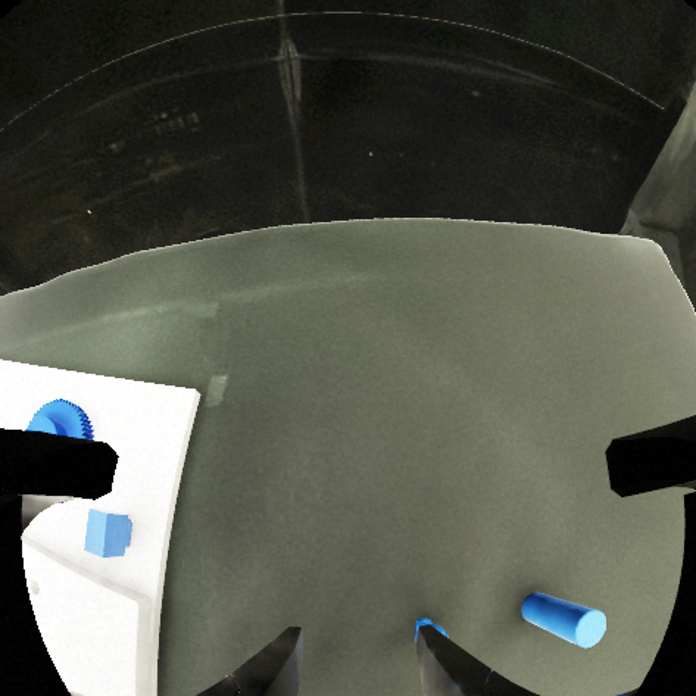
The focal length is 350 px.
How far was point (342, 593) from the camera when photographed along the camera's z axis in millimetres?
133

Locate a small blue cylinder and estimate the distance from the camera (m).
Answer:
(567, 626), 0.086 m

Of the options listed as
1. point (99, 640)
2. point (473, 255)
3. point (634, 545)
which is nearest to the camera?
point (99, 640)

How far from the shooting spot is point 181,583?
133 mm

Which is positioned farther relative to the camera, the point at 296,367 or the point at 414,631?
the point at 296,367

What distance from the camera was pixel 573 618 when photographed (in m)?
0.09

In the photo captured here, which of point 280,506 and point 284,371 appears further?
point 284,371

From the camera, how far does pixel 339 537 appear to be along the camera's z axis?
0.478 ft

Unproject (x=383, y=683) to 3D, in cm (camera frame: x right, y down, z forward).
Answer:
(1.6, 15.4, 11.0)

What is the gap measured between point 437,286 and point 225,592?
20.5cm

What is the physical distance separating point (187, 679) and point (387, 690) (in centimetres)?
10.2

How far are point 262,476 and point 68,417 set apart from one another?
0.12m

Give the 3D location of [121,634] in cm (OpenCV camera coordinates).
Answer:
(-11.0, 13.0, 10.2)

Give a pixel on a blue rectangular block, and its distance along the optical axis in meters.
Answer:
[112,533], 0.120 meters

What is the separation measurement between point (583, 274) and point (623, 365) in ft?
0.24

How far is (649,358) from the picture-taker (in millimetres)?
189

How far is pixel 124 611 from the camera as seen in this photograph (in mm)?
108

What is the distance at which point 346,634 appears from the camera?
0.12m

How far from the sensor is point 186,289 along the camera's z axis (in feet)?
0.70
